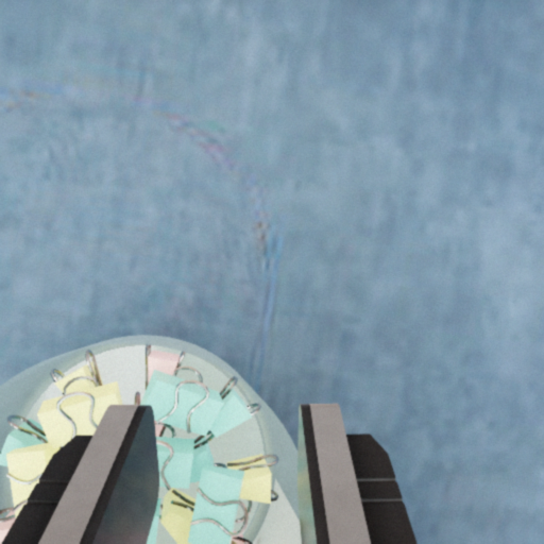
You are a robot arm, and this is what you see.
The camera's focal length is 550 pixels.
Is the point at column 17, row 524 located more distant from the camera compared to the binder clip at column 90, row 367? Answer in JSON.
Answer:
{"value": false}
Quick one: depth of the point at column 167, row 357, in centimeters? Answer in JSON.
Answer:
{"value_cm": 16.9}
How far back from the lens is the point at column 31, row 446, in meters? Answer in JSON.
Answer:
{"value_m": 0.155}
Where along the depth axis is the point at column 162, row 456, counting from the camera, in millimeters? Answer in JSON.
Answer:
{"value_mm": 153}
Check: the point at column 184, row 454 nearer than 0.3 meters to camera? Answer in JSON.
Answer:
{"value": true}
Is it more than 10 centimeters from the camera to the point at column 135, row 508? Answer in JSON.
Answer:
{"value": false}
